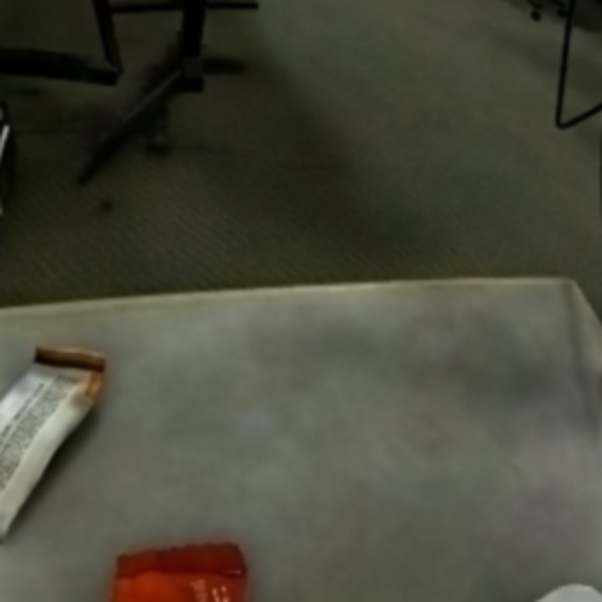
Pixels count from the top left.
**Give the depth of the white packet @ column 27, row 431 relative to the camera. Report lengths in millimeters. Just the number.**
219

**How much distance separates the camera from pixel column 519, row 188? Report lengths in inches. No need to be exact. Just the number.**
51

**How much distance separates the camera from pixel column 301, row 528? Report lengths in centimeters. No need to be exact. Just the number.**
23

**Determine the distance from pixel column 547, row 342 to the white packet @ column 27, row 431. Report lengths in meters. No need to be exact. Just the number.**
0.29

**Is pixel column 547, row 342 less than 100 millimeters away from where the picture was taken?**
No

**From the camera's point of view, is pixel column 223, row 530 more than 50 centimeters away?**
No

